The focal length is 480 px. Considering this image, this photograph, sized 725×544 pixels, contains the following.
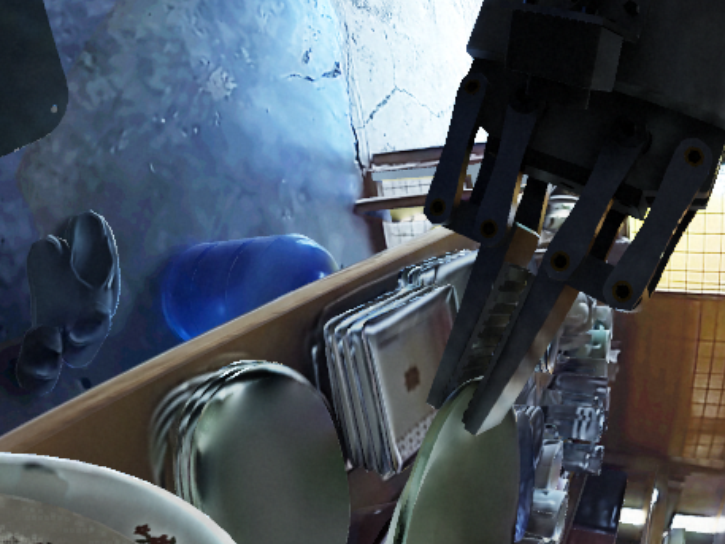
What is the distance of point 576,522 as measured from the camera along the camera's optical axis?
1.189 m

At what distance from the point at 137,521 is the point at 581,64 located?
164 mm

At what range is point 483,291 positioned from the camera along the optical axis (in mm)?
148

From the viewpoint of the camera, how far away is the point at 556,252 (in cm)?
13.0

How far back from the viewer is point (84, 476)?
0.312 ft

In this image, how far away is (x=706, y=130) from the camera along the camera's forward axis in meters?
0.107

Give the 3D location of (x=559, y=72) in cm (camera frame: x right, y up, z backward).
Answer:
(4.6, 4.9, -10.1)

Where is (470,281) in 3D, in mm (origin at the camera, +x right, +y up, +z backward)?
(35, -3, -151)

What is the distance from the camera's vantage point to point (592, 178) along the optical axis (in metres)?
0.125

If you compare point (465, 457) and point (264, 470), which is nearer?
point (465, 457)

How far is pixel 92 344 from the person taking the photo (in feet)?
2.724

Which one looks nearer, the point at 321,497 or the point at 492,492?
the point at 492,492

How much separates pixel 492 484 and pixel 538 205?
0.391ft

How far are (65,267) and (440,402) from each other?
0.873 m

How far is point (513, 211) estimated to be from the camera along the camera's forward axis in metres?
0.142

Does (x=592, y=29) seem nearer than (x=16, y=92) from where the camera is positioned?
Yes

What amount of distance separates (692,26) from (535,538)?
2.615 ft
